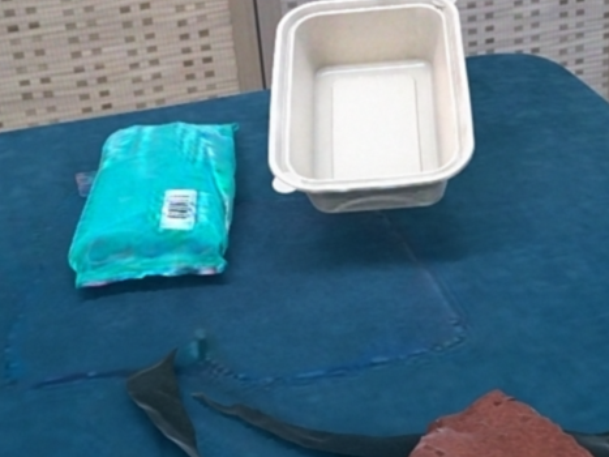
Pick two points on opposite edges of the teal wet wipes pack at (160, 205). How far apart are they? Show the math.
True span ≈ 9.6 cm
Opposite edges: (85, 205), (231, 205)
Span in the image = 231 - 85 = 146 px
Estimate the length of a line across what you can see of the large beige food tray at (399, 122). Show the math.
True span ≈ 12.8 cm
Opposite edges: (270, 110), (469, 95)
Span in the image = √((469 - 270)² + (110 - 95)²) = 200 px
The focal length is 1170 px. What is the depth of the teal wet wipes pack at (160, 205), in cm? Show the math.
Depth = focal length × true span / span in the image = 1170 × 9.6 / 146 = 76.9 cm
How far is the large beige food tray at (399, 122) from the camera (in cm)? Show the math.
Depth = focal length × true span / span in the image = 1170 × 12.8 / 200 = 74.9 cm
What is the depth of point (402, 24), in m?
0.83
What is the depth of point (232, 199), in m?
0.79
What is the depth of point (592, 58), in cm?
153.4
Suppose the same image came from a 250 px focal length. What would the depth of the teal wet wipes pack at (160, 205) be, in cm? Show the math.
Depth = focal length × true span / span in the image = 250 × 9.6 / 146 = 16.4 cm
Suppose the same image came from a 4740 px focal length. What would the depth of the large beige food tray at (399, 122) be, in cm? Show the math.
Depth = focal length × true span / span in the image = 4740 × 12.8 / 200 = 303.4 cm
